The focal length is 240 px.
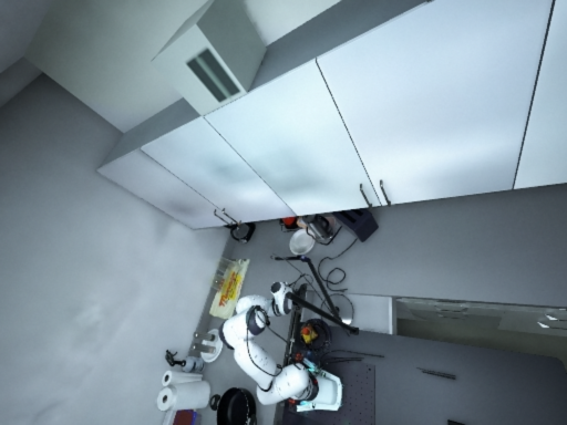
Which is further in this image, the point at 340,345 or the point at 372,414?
the point at 340,345

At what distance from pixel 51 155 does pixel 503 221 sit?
2491 millimetres

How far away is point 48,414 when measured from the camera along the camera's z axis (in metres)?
1.210

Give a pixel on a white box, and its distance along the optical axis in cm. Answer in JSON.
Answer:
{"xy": [222, 69], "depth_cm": 76.7}

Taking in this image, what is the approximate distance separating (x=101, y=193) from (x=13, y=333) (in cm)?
79.3

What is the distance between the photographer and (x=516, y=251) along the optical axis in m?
1.228

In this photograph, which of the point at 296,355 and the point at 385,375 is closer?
the point at 385,375

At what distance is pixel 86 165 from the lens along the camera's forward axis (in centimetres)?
146.4

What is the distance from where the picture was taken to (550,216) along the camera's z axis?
1.230 m

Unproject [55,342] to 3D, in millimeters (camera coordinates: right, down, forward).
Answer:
(-1180, 675, 1263)

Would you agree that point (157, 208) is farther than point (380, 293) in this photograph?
Yes

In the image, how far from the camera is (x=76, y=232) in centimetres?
138.7

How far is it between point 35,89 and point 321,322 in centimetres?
207.8

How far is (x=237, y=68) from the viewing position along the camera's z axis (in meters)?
0.797

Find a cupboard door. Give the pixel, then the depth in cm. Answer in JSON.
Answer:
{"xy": [301, 154], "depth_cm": 101.2}

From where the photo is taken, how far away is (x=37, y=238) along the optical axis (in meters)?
1.249

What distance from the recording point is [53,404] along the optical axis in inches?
48.44

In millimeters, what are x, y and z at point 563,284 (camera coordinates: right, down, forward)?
(1243, 322, 1083)

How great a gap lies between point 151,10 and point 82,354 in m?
1.735
